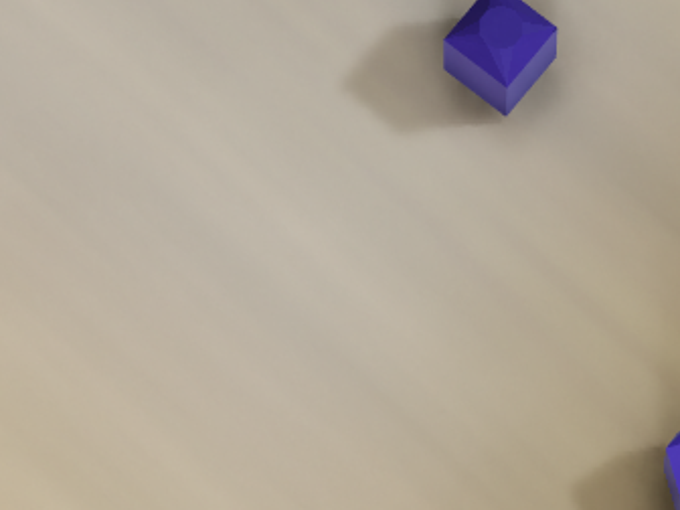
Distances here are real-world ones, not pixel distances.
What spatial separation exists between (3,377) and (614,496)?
61 mm

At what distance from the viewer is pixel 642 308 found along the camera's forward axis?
1.991ft

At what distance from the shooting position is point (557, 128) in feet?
2.008

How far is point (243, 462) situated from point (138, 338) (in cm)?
1.6

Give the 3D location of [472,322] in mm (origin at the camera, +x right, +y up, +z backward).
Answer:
(13, -7, -607)

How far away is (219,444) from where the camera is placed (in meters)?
0.604

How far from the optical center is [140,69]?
2.015 ft

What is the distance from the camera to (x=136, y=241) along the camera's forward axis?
2.000 ft

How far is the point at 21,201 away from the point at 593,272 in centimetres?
5.7

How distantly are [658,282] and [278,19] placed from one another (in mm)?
46

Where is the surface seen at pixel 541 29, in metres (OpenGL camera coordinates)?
(0.020, 0.022, -0.603)

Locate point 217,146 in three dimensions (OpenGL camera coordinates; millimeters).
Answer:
(-12, 11, -612)

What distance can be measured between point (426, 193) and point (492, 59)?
0.055 ft

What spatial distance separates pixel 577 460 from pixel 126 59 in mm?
61

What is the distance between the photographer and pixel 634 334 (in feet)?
1.988

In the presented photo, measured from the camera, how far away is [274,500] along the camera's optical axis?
23.70 inches

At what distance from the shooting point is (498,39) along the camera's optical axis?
1.974ft

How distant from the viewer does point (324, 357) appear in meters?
0.606
